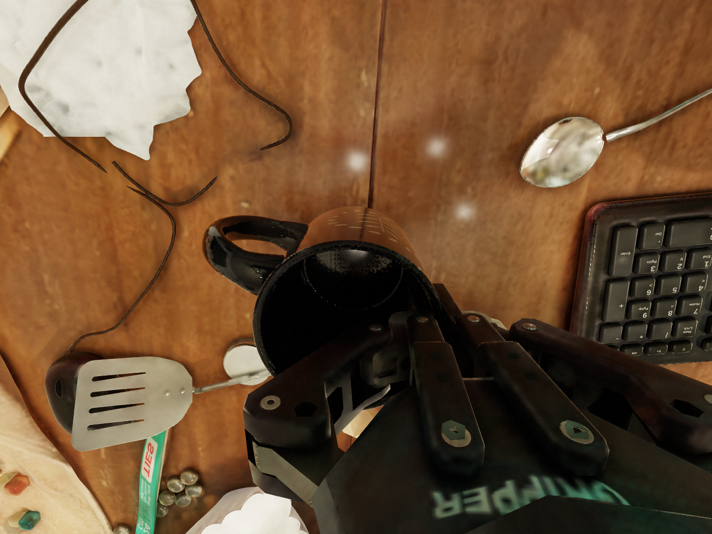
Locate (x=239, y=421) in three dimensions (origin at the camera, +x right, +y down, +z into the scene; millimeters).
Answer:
(-115, 152, 323)

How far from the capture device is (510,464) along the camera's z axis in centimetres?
6.9

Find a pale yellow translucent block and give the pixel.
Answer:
(14, 520)

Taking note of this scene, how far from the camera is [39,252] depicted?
26.6 centimetres

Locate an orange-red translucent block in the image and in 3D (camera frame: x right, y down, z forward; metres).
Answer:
[13,480], at (-0.352, 0.220, 0.336)

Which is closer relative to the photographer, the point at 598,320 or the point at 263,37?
the point at 263,37

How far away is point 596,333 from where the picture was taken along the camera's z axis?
266 mm

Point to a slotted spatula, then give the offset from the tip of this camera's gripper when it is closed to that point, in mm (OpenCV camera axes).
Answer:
(165, 411), offset (-198, 105, 108)

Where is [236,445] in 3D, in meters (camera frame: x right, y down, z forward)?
(-0.122, 0.181, 0.333)

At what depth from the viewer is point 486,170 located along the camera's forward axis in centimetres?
24.1

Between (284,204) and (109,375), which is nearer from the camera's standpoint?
(284,204)

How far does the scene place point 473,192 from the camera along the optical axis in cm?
24.7

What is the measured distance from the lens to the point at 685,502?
0.201 ft

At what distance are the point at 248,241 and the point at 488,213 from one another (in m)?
0.189

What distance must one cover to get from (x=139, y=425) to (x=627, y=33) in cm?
45.7

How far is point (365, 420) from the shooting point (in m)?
0.286

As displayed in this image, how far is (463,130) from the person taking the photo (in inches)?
9.15

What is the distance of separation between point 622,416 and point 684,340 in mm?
244

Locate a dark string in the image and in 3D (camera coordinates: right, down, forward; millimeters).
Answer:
[47, 43], at (-157, -114, 166)

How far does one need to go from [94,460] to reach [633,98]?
1.882 feet

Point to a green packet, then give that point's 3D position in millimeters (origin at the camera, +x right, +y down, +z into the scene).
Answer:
(157, 444), at (-188, 168, 309)

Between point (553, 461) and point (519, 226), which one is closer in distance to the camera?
point (553, 461)
